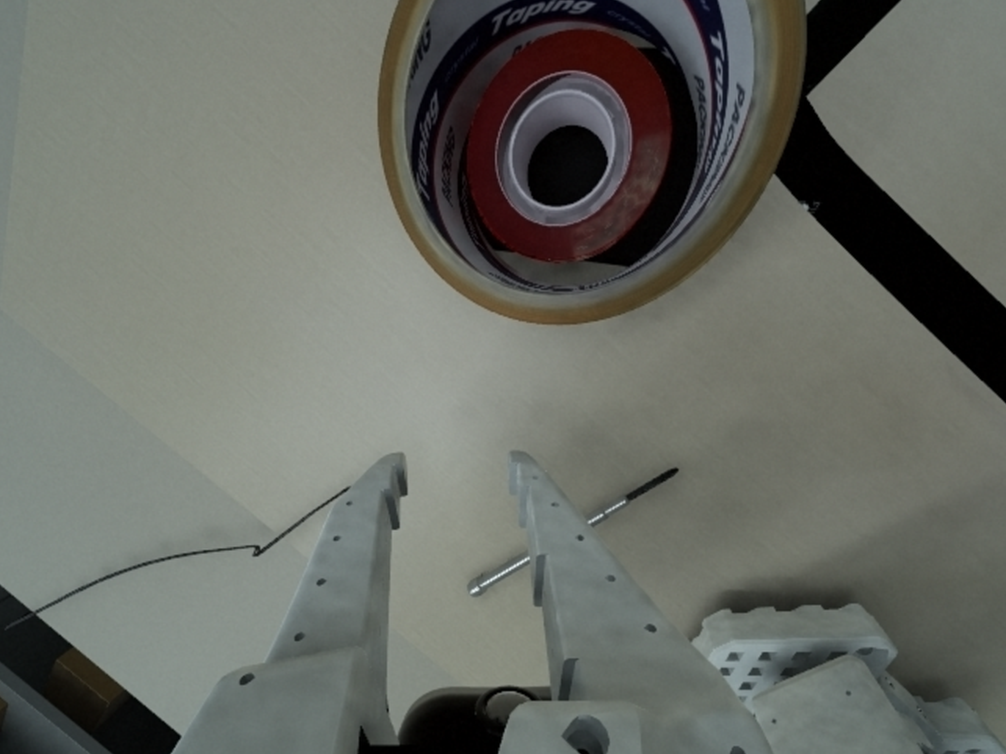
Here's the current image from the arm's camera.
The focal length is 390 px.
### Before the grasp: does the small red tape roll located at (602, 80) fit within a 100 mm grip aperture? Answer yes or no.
yes

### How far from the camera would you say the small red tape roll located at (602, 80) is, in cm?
10.0 cm

